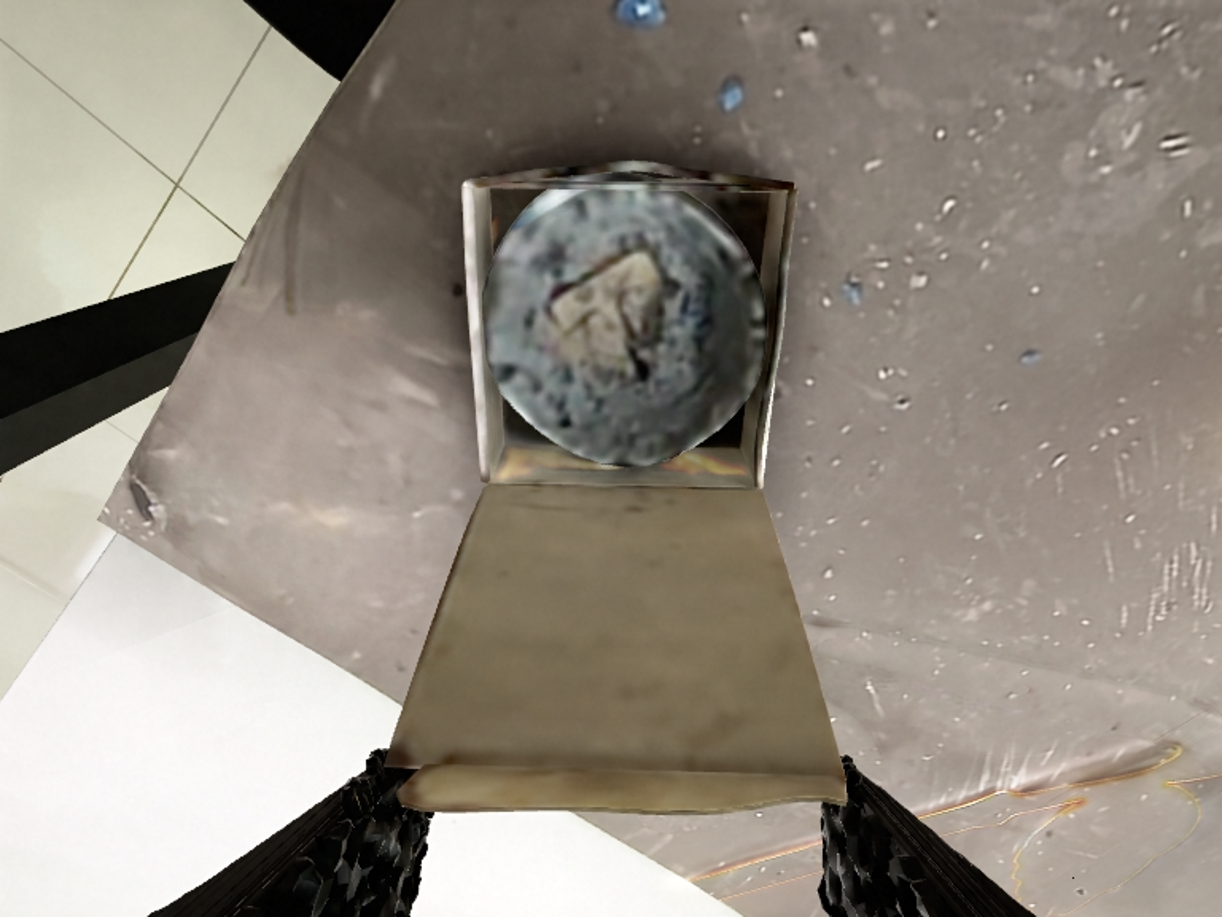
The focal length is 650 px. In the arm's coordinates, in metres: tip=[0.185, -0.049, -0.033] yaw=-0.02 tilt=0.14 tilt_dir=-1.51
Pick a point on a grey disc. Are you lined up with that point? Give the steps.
Grey disc: at (635, 330)
Going straight down, the gripper lands at: (625, 538)
Gap right in the picture ≈ 0.002 m
Gap up in the picture ≈ 0.050 m
Picture right, in the arm's axes = (cos(yaw), sin(yaw)) = (cos(-0.02), sin(-0.02)) = (1.000, -0.020)
Picture up, in the arm's axes = (-sin(yaw), cos(yaw)) = (0.020, 1.000)
Move = gap right × picture right + gap up × picture up = 0.002 × (1.000, -0.020) + 0.050 × (0.020, 1.000) = (0.003, 0.050) m
New position = tip + move = (0.185, -0.049) + (0.003, 0.050) = (0.188, 0.001) m
Length of the move = √(0.003² + 0.050²) = 0.050 m
Lined up (within 0.02 m)? 0.050 ≥ 0.02, so no
